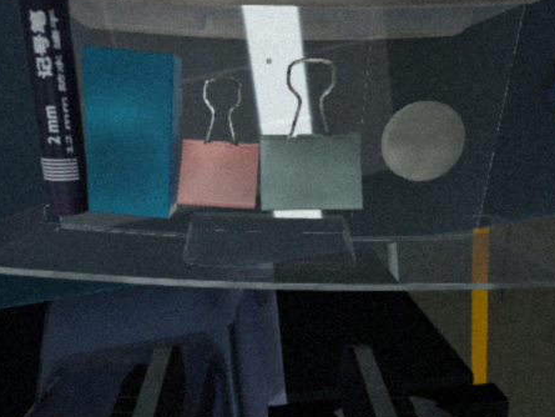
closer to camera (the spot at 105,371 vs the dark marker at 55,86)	dark marker at 55,86
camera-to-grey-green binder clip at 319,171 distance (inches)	6
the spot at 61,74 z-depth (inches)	5
